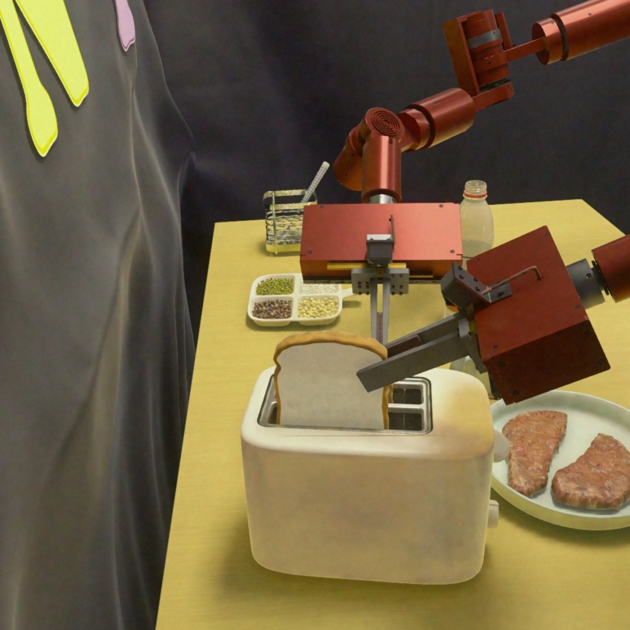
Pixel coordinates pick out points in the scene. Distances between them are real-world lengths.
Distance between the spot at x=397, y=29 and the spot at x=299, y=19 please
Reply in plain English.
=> The distance from the spot at x=397, y=29 to the spot at x=299, y=19 is 25.0 centimeters.
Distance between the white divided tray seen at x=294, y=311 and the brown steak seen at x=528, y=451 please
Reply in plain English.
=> The distance from the white divided tray seen at x=294, y=311 to the brown steak seen at x=528, y=451 is 43.4 centimeters.
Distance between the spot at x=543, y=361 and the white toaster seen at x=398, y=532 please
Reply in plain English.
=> The distance from the spot at x=543, y=361 to the white toaster seen at x=398, y=532 is 22.1 centimeters.
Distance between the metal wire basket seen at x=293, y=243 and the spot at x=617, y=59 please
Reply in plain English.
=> The distance from the metal wire basket seen at x=293, y=243 to the spot at x=617, y=59 is 112.3 centimeters.
